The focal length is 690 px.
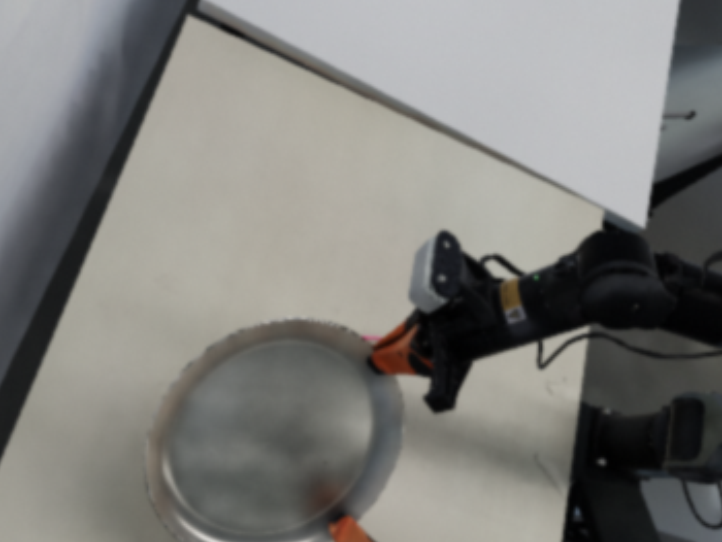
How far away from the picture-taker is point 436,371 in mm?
586

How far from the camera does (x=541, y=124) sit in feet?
3.710

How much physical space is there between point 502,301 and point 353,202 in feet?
1.335

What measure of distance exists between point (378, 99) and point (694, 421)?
1.954ft

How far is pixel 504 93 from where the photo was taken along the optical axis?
3.672 ft

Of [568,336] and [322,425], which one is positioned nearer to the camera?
[322,425]

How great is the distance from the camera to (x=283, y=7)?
0.999 metres

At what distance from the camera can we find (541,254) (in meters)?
1.060

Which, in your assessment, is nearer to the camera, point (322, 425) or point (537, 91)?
point (322, 425)

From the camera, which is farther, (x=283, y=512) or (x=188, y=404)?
(x=283, y=512)

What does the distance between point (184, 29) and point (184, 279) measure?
35.3cm

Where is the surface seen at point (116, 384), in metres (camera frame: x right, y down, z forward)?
(-0.277, 0.128, 0.755)

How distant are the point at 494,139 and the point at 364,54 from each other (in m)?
0.234

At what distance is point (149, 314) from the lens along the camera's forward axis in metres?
0.795

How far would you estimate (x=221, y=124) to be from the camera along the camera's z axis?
0.909 metres

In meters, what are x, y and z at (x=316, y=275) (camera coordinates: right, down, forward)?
(-0.059, 0.006, 0.899)

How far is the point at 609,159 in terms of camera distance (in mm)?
1167

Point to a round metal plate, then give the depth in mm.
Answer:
[279,400], 653 mm
